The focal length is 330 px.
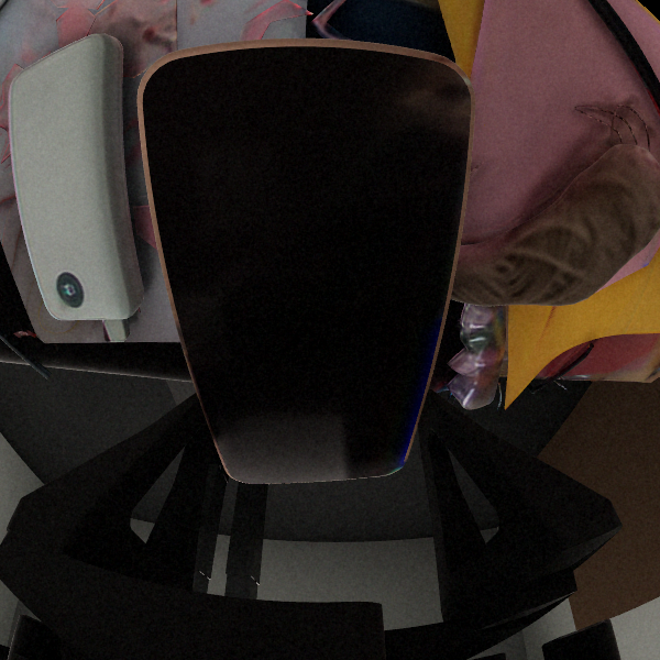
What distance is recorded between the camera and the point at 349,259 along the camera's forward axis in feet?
0.25

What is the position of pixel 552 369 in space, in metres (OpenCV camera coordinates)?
(0.210, 0.033, 0.258)

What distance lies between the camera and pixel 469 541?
81mm

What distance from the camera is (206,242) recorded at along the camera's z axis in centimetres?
7.0

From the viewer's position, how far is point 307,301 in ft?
0.27

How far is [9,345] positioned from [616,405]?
200.2cm

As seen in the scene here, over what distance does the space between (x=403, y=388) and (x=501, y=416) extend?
5.422 feet

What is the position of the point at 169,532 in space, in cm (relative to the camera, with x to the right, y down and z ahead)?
(-5.0, 6.3, 7.9)

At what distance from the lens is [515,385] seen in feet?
0.67

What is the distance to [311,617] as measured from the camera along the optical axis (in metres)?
0.03

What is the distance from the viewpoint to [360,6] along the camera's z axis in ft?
0.34

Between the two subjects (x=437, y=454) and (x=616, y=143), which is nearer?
(x=437, y=454)

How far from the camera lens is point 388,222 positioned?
7.3 centimetres

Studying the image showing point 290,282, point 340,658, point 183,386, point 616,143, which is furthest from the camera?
point 183,386

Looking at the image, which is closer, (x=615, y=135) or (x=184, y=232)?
(x=184, y=232)

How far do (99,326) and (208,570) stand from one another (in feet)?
1.70

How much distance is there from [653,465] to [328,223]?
175.1 cm
